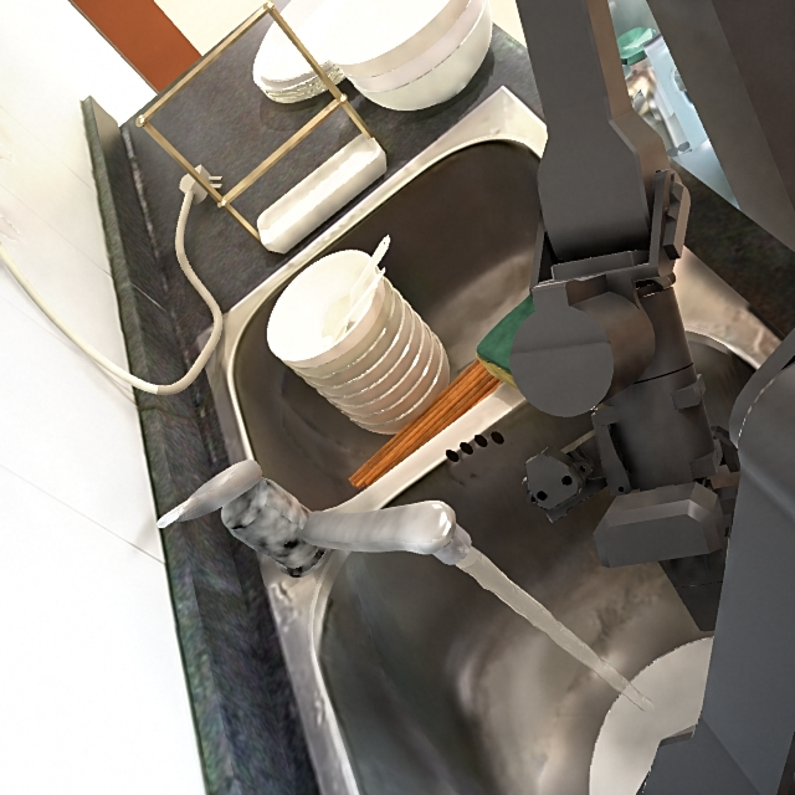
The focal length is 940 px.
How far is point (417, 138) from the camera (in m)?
0.89
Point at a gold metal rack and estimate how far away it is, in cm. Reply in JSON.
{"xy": [225, 200], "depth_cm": 87.6}
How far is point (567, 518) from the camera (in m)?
0.72
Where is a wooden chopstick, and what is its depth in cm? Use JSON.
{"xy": [375, 468], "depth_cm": 82.9}
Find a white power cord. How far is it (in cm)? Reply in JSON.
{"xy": [75, 336], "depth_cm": 75.8}
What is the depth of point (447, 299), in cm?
93.1
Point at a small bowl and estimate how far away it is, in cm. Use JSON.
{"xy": [372, 393], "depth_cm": 80.9}
